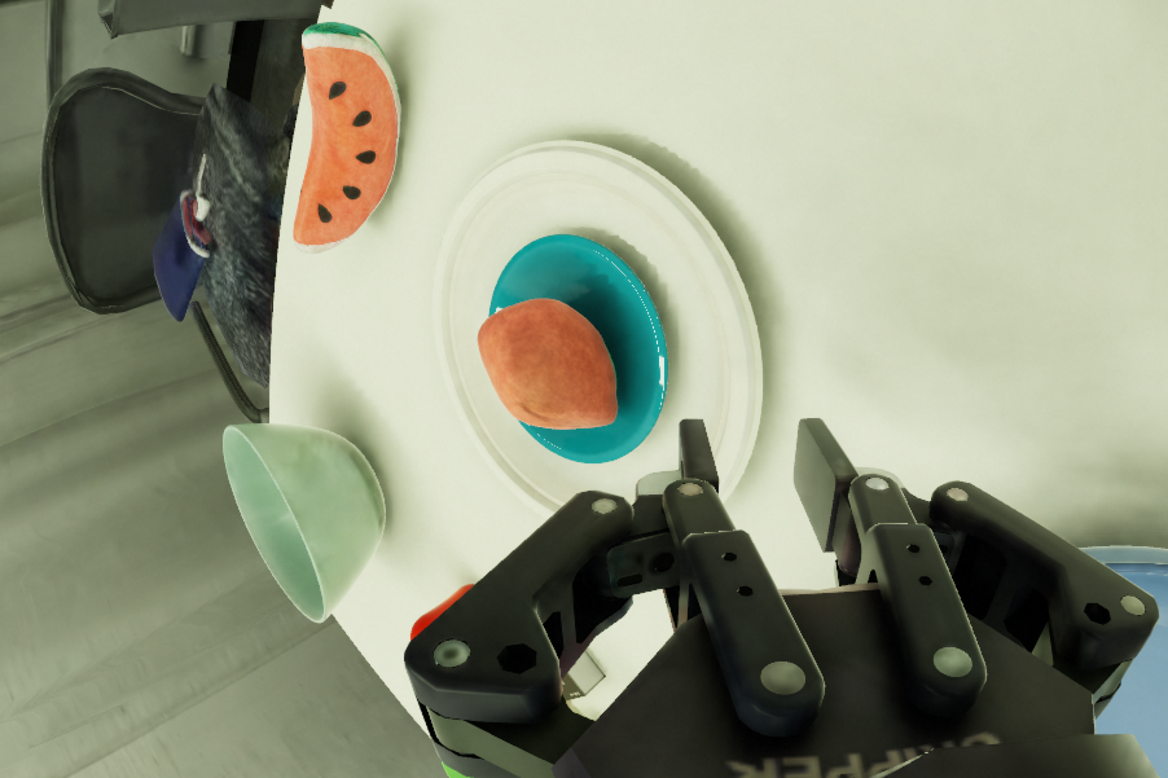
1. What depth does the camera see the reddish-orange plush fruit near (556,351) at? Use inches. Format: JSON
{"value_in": 8.3}
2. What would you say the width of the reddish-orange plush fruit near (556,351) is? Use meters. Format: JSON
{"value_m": 0.045}
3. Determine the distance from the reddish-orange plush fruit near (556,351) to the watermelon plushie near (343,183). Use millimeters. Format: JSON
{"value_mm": 172}
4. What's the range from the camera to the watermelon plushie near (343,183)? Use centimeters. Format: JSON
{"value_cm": 28.1}
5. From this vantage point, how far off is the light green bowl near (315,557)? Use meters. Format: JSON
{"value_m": 0.355}
